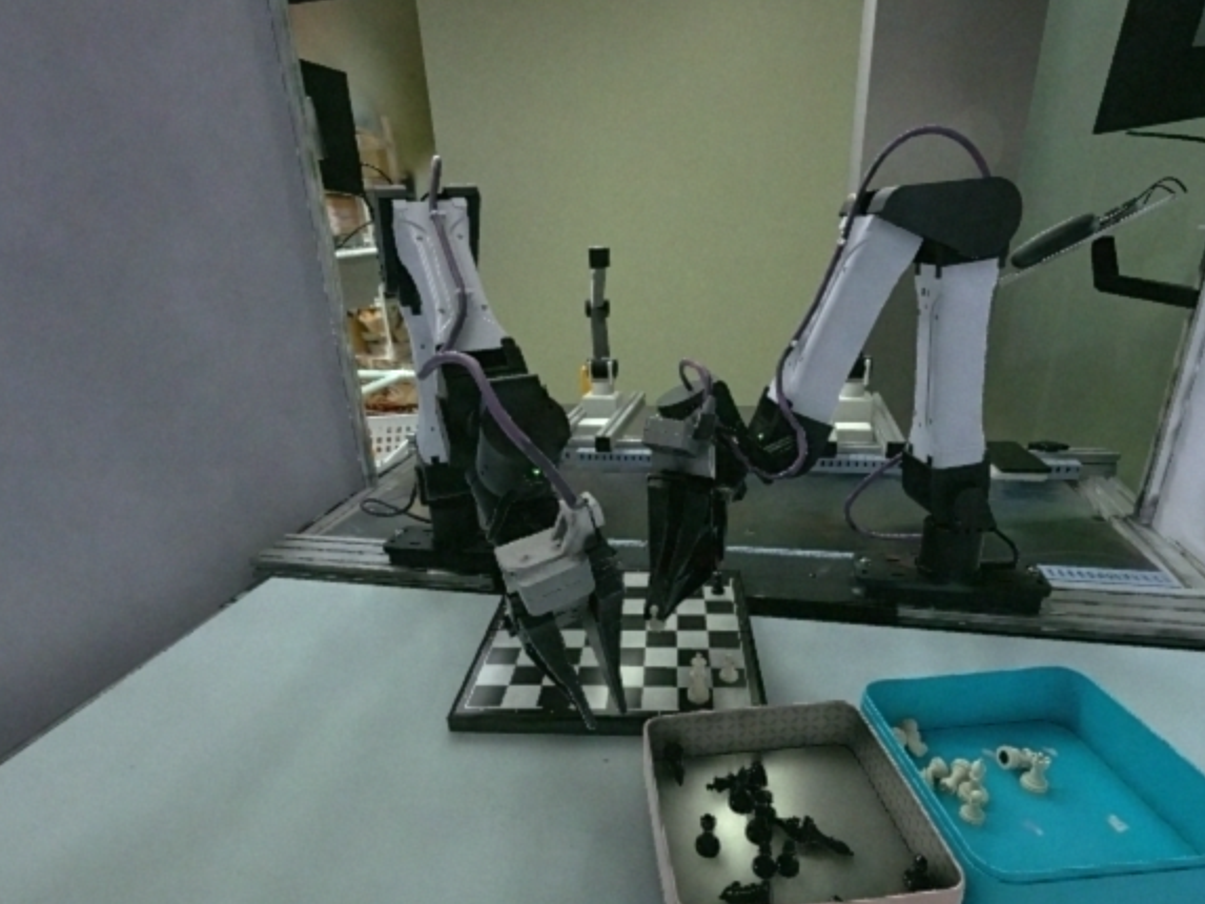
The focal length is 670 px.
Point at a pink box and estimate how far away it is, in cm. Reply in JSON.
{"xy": [854, 768], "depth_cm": 53.0}
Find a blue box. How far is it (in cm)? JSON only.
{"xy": [1029, 877], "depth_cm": 37.9}
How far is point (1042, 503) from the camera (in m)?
1.01
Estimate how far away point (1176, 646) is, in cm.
69.3
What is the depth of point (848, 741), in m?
0.55
